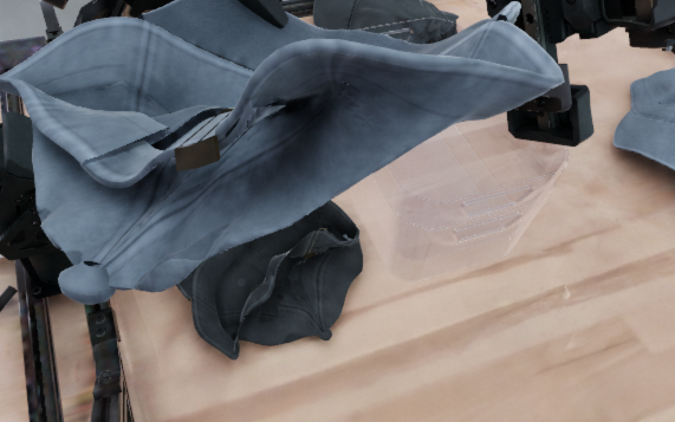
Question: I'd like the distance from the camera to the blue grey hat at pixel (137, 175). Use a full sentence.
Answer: The blue grey hat at pixel (137, 175) sits 178 mm from the camera.

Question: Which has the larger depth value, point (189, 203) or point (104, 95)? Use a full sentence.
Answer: Between point (189, 203) and point (104, 95), the more distant from the lens is point (104, 95).

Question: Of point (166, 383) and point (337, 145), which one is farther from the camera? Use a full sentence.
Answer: Checking point (337, 145) against point (166, 383), the farther from the camera turns out to be point (166, 383).

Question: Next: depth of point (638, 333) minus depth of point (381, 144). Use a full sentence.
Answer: Along the optical axis, point (638, 333) is offset behind point (381, 144) by 460 mm.

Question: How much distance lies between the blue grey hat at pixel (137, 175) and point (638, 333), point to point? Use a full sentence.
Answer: The 3D distance between the blue grey hat at pixel (137, 175) and point (638, 333) comes to 571 mm.

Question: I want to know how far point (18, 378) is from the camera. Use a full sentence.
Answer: As far as I can tell, point (18, 378) is 540 mm from the camera.

